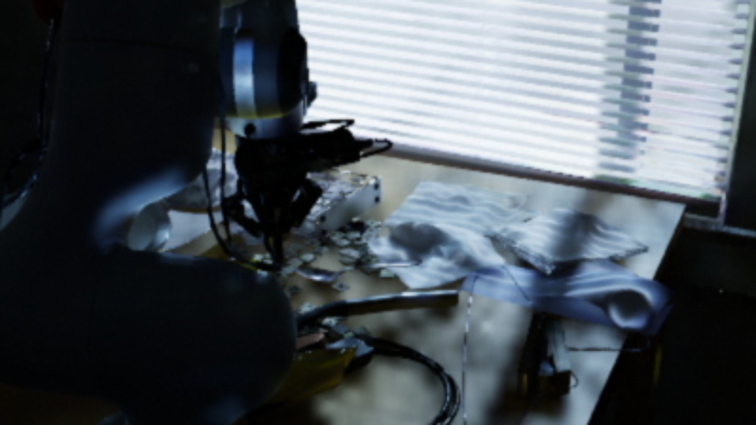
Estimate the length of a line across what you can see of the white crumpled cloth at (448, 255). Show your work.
True size ~ 17.3 cm
Endpoints: (375, 255), (498, 255)
Size in the image = 498 - 375 = 123 px
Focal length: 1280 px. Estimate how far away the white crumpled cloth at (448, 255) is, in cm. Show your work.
Distance from the camera = focal length * true size / size in the image = 1280 * 17.3 / 123 = 180.0 cm
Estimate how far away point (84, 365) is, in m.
0.873
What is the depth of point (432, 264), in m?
1.777
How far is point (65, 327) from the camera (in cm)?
86.7
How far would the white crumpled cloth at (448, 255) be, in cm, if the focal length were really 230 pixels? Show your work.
Distance from the camera = focal length * true size / size in the image = 230 * 17.3 / 123 = 32.3 cm
